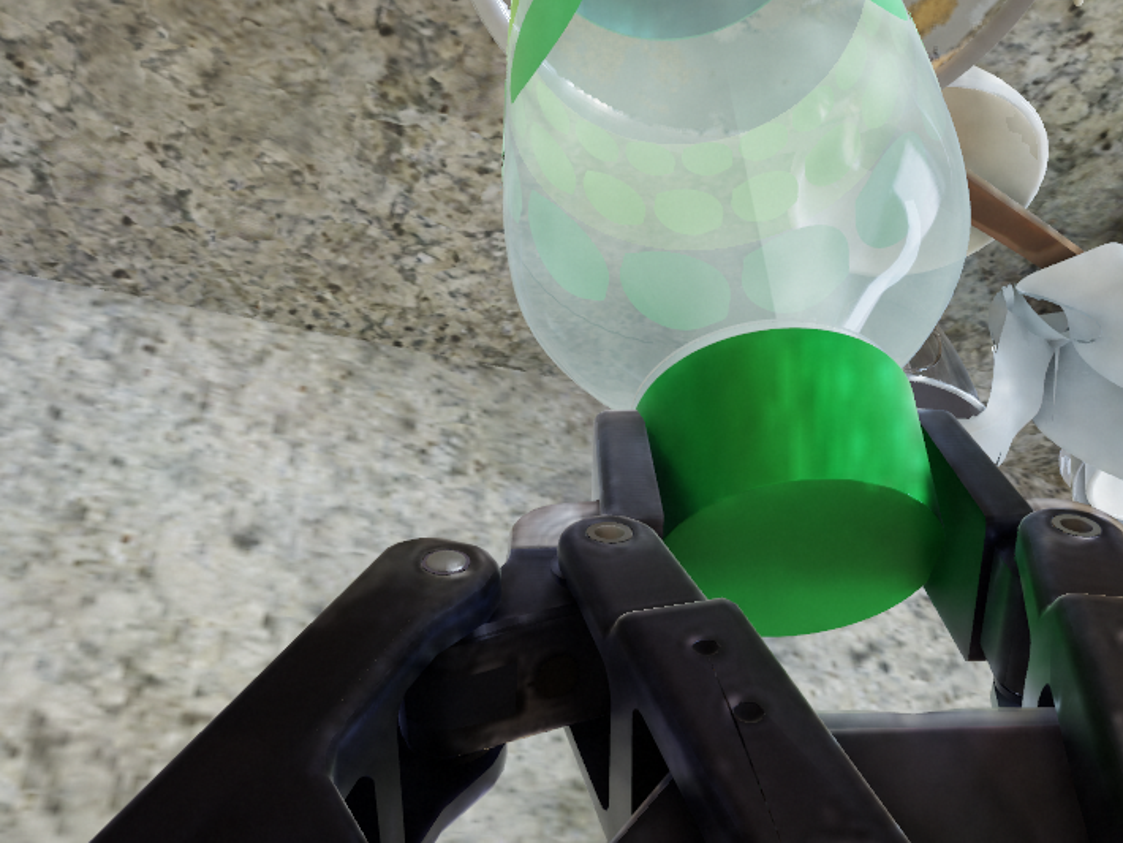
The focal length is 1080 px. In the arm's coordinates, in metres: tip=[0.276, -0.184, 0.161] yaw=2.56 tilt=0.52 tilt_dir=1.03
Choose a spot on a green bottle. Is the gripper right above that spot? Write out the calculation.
Green bottle: at (691, 109)
Where the gripper would land: above the picture
Gap right in the picture ≈ -0.012 m
Gap up in the picture ≈ 0.041 m (as if seen from straight overhead; perspective puts the point's pixel below the landing spot)
Picture right, in the arm's axes = (cos(yaw), sin(yaw)) = (cos(2.56), sin(2.56)) = (-0.836, 0.549)
Picture up, in the arm's axes = (-sin(yaw), cos(yaw)) = (-0.549, -0.836)
Move = gap right × picture right + gap up × picture up = -0.012 × (-0.836, 0.549) + 0.041 × (-0.549, -0.836) = (-0.012, -0.041) m
Goal = tip + move = (0.276, -0.184) + (-0.012, -0.041) = (0.264, -0.225) m
Length of the move = √((-0.012)² + (-0.041)²) = 0.043 m
Lined up (within 0.02 m)? 0.043 ≥ 0.02, so no
